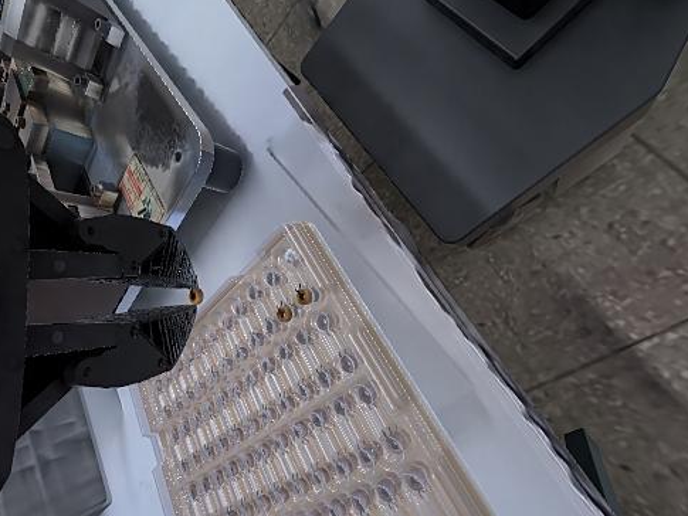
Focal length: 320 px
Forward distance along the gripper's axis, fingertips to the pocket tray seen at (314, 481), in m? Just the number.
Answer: 0.006
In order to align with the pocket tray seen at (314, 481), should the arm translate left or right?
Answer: right
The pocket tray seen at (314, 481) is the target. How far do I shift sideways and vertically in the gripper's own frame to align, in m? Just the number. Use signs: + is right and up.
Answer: (0.075, -0.106)
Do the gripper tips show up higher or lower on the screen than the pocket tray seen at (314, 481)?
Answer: higher
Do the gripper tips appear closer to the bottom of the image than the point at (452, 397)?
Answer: no
